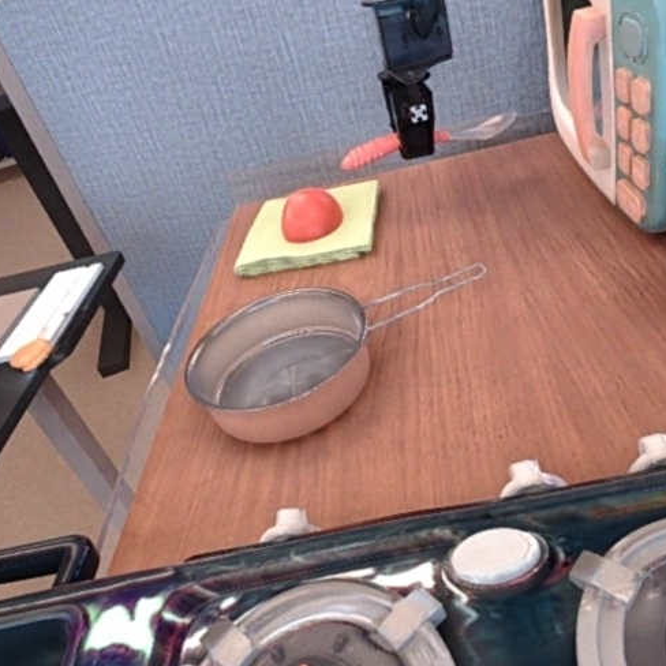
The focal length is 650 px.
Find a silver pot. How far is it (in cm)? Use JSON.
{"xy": [303, 373], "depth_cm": 36.0}
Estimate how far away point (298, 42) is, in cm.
61.3
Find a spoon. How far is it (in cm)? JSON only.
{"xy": [386, 143], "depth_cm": 47.3}
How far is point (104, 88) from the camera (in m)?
0.67
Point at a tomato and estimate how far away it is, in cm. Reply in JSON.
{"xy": [315, 212], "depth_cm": 47.6}
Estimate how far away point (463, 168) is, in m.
0.54
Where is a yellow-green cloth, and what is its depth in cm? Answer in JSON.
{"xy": [272, 254], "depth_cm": 46.5}
